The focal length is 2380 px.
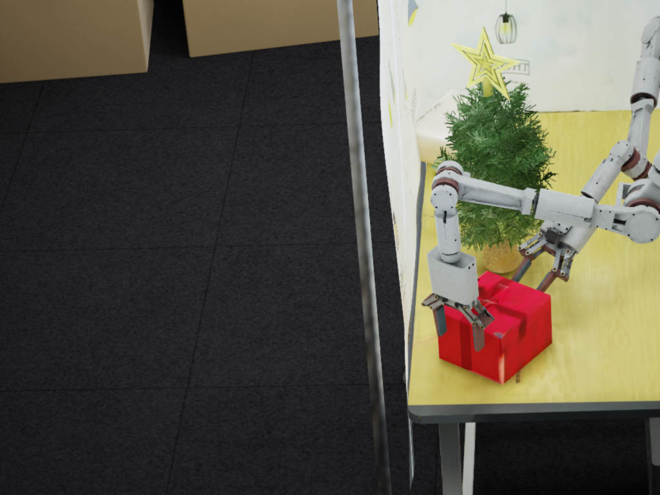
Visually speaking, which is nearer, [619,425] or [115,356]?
[619,425]

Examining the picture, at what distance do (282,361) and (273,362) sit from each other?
2.2 cm

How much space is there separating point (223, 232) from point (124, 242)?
0.842ft

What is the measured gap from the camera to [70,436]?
18.019 feet

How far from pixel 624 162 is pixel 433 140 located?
587 mm

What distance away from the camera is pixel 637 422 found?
5375 millimetres

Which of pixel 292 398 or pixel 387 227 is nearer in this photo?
pixel 292 398

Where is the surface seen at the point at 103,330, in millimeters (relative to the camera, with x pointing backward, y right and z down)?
(-5835, -556, 205)

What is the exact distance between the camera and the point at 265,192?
6310mm

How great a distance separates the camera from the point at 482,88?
14.479 feet

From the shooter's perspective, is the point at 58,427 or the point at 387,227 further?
the point at 387,227

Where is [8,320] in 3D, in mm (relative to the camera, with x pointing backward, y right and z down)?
(-5906, -800, 180)

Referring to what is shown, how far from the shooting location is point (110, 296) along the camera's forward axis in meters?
5.957

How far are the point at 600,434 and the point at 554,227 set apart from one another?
3.507 feet

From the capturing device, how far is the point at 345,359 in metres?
5.661

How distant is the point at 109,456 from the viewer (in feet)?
17.786

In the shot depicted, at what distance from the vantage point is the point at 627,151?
4.435 meters
